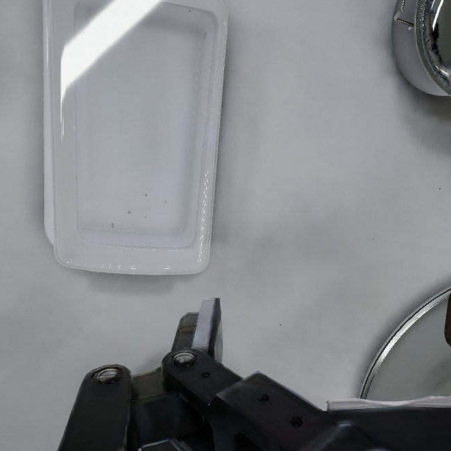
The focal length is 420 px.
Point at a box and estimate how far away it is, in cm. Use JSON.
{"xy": [120, 169], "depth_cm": 19.7}
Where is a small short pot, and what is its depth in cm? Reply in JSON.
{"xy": [416, 75], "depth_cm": 27.6}
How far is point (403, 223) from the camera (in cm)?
32.3
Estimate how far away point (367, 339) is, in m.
0.349
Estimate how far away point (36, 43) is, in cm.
24.8
